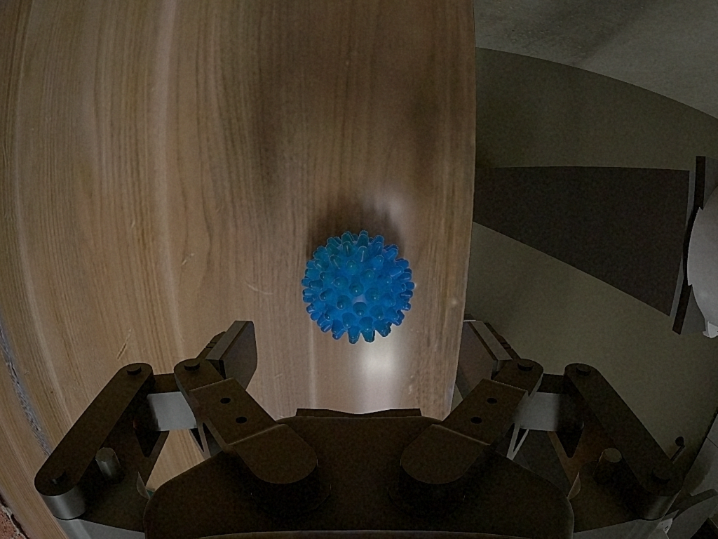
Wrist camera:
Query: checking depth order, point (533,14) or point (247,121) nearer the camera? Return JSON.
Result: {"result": "point (247,121)"}
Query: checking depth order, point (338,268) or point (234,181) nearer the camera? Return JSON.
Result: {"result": "point (338,268)"}
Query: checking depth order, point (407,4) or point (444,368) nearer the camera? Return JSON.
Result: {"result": "point (407,4)"}
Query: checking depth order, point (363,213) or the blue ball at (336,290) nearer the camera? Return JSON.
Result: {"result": "blue ball at (336,290)"}
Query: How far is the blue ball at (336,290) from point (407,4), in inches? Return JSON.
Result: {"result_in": 7.8}
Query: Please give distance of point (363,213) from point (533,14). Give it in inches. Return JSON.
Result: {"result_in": 33.6}
